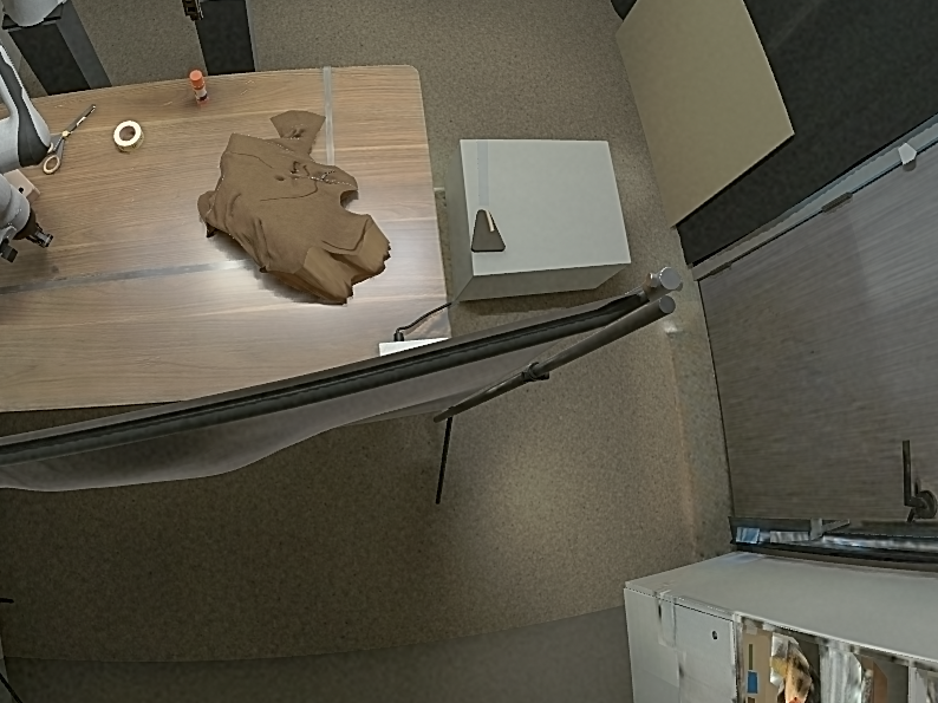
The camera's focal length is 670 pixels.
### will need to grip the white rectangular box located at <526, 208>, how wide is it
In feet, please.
1.9 feet

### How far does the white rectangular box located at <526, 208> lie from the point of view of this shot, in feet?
6.8 feet

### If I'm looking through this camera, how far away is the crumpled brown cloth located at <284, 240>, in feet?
4.1 feet

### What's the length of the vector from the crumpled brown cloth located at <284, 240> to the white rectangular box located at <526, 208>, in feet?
3.4 feet

